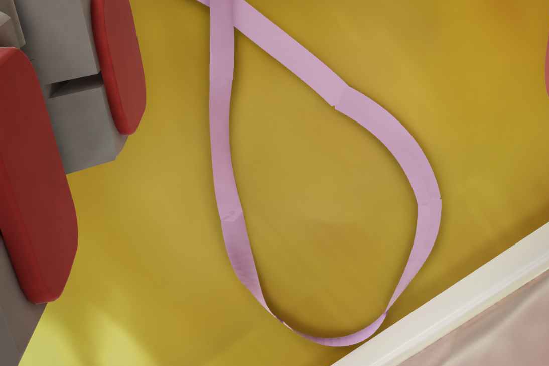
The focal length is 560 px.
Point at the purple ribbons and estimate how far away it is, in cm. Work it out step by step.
Location: (227, 5)
Edges: (213, 177), (418, 144)
Span in pixels = √((418 - 213)² + (177 - 144)²) = 208 px
Actual span ≈ 8.0 cm
Distance = focal length × actual span / span in pixels = 560 × 8.0 / 208 = 21.5 cm
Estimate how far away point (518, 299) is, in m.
0.217
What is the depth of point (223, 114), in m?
0.209
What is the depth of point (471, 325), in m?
0.222
